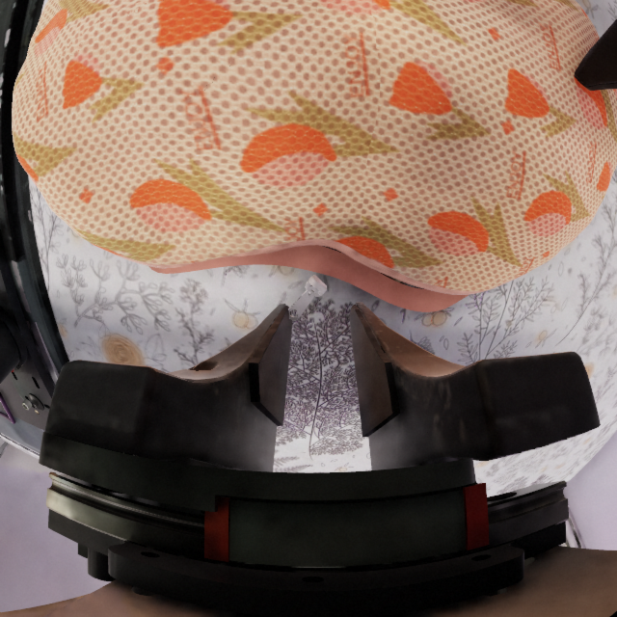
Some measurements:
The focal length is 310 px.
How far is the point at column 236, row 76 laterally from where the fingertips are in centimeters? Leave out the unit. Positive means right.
-2.7
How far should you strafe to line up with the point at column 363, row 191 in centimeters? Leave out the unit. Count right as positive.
1.7
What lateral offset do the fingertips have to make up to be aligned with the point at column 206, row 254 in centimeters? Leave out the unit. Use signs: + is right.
-4.8
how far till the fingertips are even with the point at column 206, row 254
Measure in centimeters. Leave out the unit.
0.5
